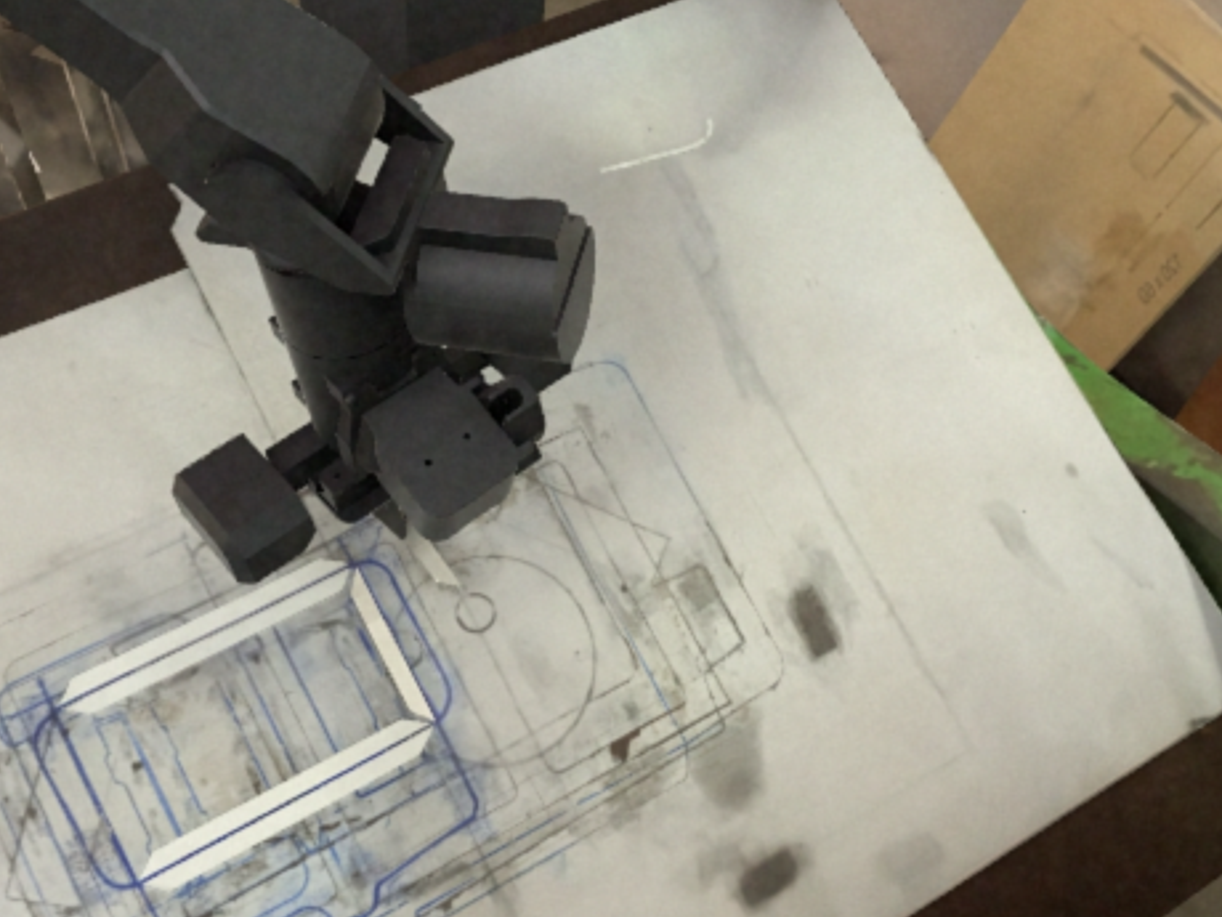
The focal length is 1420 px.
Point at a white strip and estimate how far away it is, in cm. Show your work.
Position in the image: (362, 604)
Endpoints: (353, 580), (422, 714)
Apparent span = √((422 - 353)² + (714 - 580)²) = 151 px
Physical span ≈ 7.7 cm
Distance from the camera = focal length × physical span / apparent span = 1420 × 7.7 / 151 = 72.4 cm
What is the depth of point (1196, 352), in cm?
168.6
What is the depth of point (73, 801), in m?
0.68
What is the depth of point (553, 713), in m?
0.74
